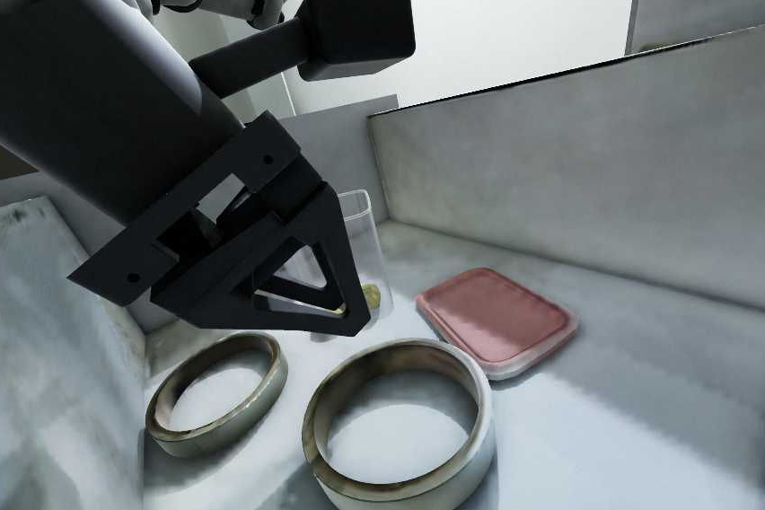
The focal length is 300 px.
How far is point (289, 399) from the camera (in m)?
0.193
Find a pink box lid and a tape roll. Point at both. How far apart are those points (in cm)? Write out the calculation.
Pink box lid: at (490, 315), depth: about 21.7 cm
Tape roll: at (398, 499), depth: about 11.2 cm
Gap in the image plane: about 8.5 cm
Depth gap = 21.7 - 11.2 = 10.5 cm
Straight-line distance = sqrt(gap in the image plane^2 + depth gap^2) = sqrt(8.5^2 + 10.5^2) = 13.5 cm
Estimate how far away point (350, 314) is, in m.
0.147
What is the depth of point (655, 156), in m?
0.186
